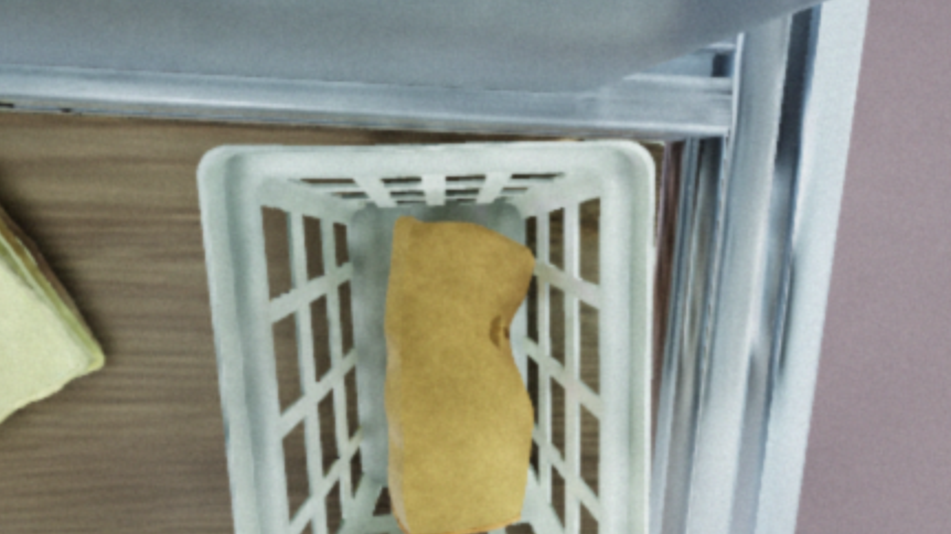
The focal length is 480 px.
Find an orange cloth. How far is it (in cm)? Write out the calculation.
Location: (435, 477)
Edge pixels: (386, 379), (522, 381)
Size in the image = √((522 - 386)² + (381 - 379)²) = 136 px
Physical size ≈ 4.2 cm
Distance from the camera = focal length · physical size / size in the image = 480 · 4.2 / 136 = 14.8 cm
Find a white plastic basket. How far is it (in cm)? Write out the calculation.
Location: (625, 274)
Edge pixels: (220, 400), (650, 400)
Size in the image = 650 - 220 = 430 px
Physical size ≈ 10.5 cm
Distance from the camera = focal length · physical size / size in the image = 480 · 10.5 / 430 = 11.7 cm
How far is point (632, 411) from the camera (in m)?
0.126
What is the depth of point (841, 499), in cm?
35.8
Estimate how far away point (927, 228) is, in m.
0.332
